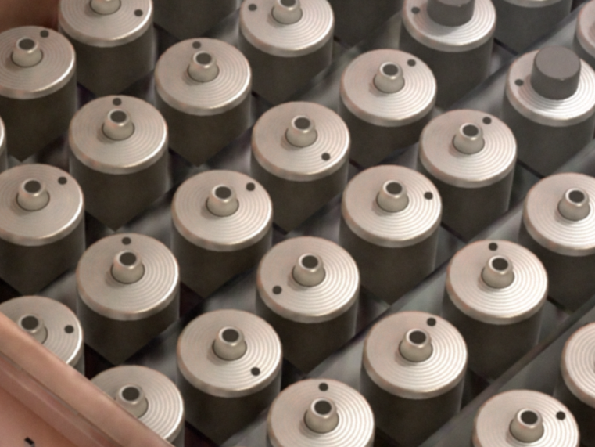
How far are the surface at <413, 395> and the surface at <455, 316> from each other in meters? Approx. 0.041 m
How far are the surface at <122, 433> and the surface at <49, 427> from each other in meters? Approx. 0.054 m
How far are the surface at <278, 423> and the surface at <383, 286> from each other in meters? Approx. 0.087 m
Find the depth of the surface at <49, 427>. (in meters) Approx. 0.835 m
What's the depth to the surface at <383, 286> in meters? Approx. 0.908 m
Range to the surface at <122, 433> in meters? Approx. 0.787 m
